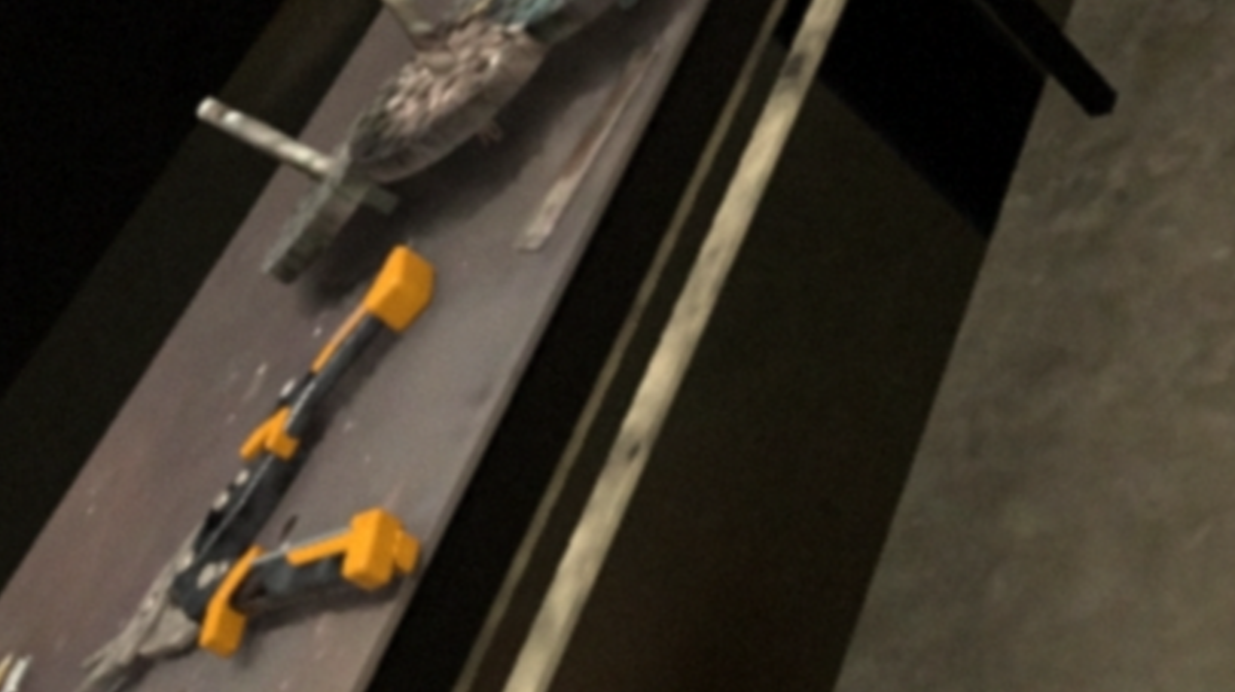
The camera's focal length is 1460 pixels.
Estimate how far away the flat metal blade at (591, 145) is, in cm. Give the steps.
True size ≈ 11.6 cm
Edges: (524, 252), (655, 46)
Size in pixels = √((655 − 524)² + (252 − 46)²) = 244 px
Depth = focal length × true size ÷ size in pixels = 1460 × 11.6 ÷ 244 = 69.4 cm
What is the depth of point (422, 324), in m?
0.683
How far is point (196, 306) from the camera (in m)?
0.944
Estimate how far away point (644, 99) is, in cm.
67.0
